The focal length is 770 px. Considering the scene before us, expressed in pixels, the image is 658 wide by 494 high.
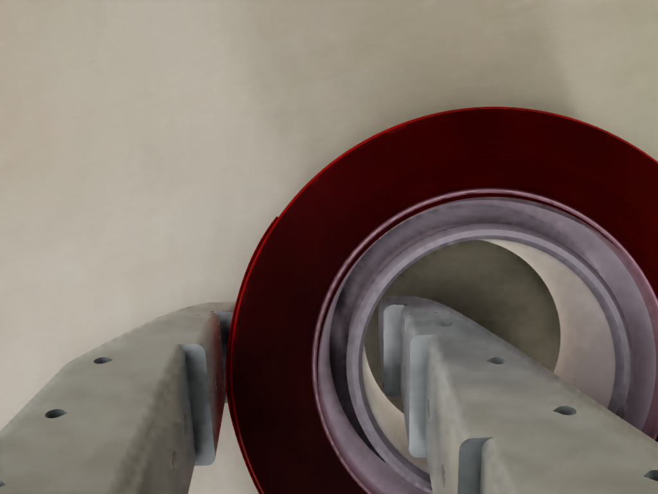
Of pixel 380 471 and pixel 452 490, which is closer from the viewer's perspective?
pixel 452 490

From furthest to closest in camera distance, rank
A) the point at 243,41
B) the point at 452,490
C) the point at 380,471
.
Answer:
the point at 243,41 > the point at 380,471 > the point at 452,490

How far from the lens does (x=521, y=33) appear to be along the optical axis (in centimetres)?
12.8

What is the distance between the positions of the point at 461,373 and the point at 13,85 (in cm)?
9.6

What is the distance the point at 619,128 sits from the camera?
128 mm

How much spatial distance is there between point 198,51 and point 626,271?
3.10 inches

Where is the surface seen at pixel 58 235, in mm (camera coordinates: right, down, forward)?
(-45, -2, 128)

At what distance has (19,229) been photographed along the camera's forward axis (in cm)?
12.8

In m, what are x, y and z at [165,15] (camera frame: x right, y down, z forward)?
(-0.027, -0.038, 0.128)

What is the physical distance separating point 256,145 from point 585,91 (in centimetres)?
5.5

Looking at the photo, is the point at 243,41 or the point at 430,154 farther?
the point at 243,41

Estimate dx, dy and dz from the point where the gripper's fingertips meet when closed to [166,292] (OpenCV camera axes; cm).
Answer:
(-2.0, -0.2, 3.2)

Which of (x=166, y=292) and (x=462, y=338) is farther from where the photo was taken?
(x=166, y=292)

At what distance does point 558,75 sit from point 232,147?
55 millimetres

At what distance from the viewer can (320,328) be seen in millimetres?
80

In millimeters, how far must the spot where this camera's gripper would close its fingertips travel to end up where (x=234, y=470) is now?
43

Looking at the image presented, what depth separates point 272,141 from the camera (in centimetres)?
12.8

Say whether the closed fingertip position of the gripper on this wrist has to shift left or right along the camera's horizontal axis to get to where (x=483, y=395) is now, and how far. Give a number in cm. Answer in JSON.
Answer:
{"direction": "right", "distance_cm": 2.0}

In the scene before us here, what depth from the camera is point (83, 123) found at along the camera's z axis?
0.13 m

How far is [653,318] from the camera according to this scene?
0.08m

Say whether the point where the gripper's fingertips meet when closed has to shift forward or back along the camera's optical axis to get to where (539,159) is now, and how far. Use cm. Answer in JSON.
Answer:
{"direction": "back", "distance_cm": 1.7}

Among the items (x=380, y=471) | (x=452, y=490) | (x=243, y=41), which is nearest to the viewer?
(x=452, y=490)

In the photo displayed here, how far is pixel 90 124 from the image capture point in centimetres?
12.8

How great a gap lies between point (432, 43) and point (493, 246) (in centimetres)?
3.5

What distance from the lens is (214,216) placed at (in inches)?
5.03

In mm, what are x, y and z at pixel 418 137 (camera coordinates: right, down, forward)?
(9, -11, 79)

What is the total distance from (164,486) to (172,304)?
0.214 ft
